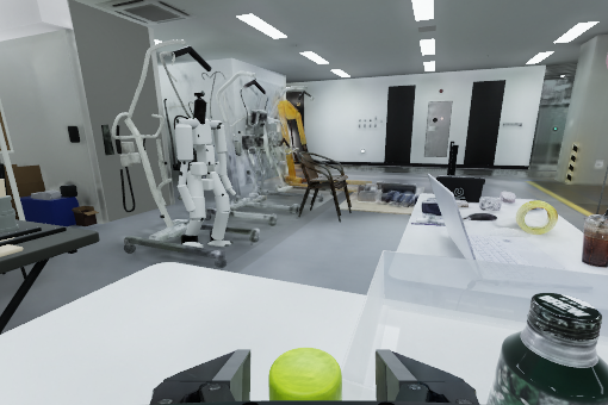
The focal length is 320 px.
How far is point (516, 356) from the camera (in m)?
0.21
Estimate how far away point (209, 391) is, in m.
0.10
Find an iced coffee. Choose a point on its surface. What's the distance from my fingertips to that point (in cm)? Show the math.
Where the fingertips would meet: at (313, 378), depth ≈ 14.0 cm
Iced coffee: at (601, 232), depth ≈ 81.8 cm
Ahead = object depth − fingertip depth = 81.8 − 14.0 = 67.8 cm
Right of the fingertips ≈ 75.1 cm
Down from the fingertips ≈ -3.8 cm
Total distance = √(ahead² + right² + down²) = √(67.8² + 75.1² + (-3.8)²) = 101.2 cm
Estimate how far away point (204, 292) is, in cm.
51.5
